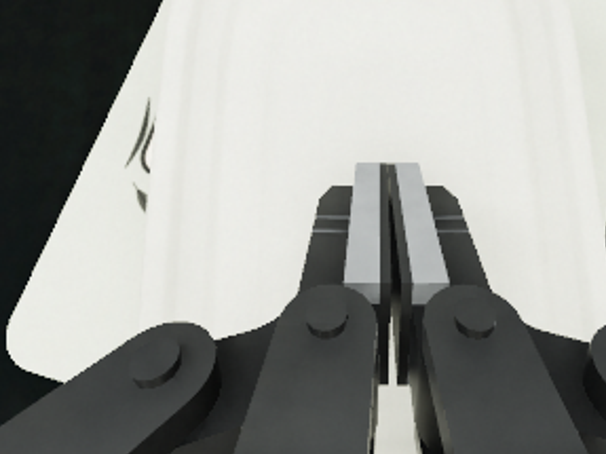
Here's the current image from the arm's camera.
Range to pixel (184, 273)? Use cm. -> 12.1 cm
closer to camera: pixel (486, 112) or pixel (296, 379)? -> Pixel (296, 379)
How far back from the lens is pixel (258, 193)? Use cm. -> 11.6 cm
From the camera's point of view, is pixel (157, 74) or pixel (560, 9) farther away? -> Pixel (157, 74)
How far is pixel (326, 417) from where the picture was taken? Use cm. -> 4.5 cm
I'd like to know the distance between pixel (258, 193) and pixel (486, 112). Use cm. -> 6.8 cm
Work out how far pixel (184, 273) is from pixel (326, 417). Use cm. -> 8.3 cm
